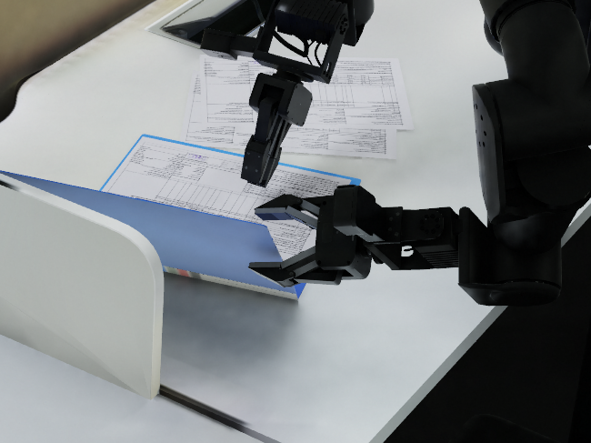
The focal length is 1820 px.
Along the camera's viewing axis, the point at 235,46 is 7.7 feet out.
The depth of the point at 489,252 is 6.3 feet.
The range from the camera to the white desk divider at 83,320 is 6.6 feet.
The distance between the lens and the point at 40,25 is 8.6 feet.
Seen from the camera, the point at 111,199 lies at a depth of 6.6 feet.
